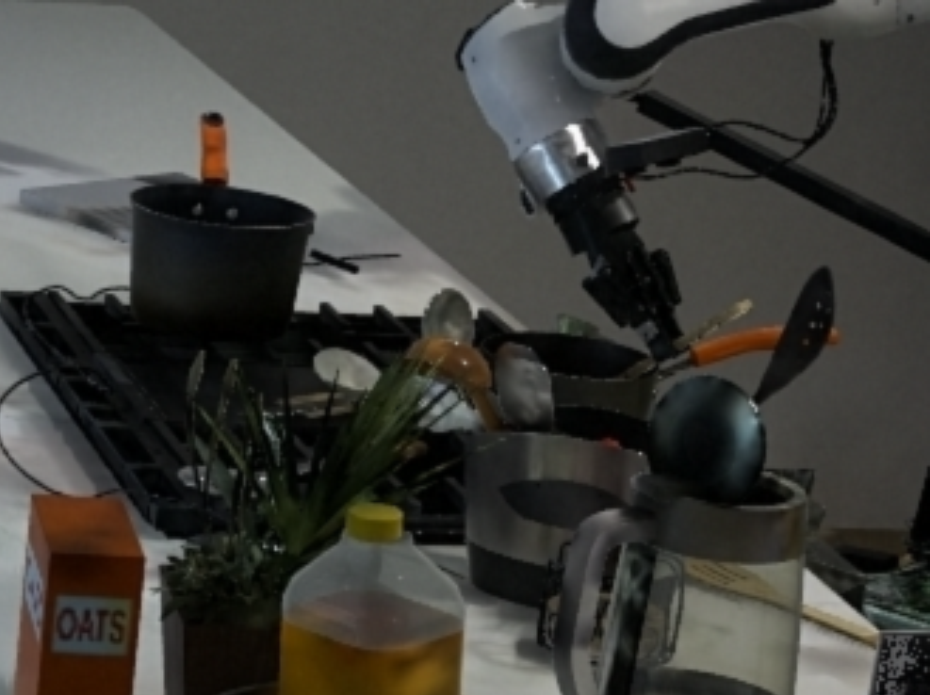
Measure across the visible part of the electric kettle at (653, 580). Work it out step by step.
True span ≈ 18.3 cm
Opposite edges: (566, 573), (802, 594)
Span in the image = √((802 - 566)² + (594 - 573)²) = 237 px
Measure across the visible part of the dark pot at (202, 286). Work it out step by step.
True span ≈ 17.9 cm
Opposite edges: (133, 210), (304, 250)
Span in the image = √((304 - 133)² + (250 - 210)²) = 176 px
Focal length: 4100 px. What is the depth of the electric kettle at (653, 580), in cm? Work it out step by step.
Distance from the camera = focal length × true span / span in the image = 4100 × 18.3 / 237 = 316.6 cm
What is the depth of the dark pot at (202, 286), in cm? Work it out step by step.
Distance from the camera = focal length × true span / span in the image = 4100 × 17.9 / 176 = 417.0 cm
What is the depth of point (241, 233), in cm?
411.4
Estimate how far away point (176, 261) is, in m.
4.14
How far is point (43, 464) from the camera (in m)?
3.80
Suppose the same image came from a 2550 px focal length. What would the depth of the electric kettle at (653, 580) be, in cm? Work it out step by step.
Distance from the camera = focal length × true span / span in the image = 2550 × 18.3 / 237 = 196.9 cm
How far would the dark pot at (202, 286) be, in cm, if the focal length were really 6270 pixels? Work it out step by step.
Distance from the camera = focal length × true span / span in the image = 6270 × 17.9 / 176 = 637.7 cm
